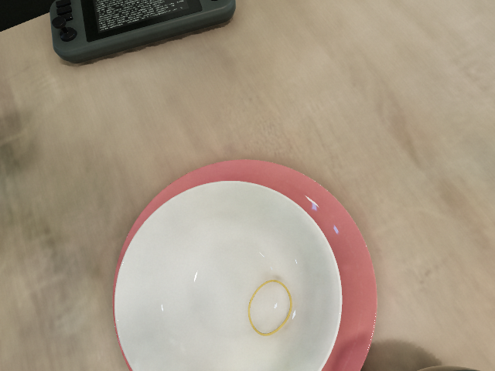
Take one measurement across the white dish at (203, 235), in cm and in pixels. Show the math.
Actual span ≈ 16.4 cm
Opposite edges: (117, 275), (339, 275)
Span in pixels = 339 - 117 = 222 px
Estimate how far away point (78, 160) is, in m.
0.315
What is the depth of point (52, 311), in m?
0.265
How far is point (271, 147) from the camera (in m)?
0.307
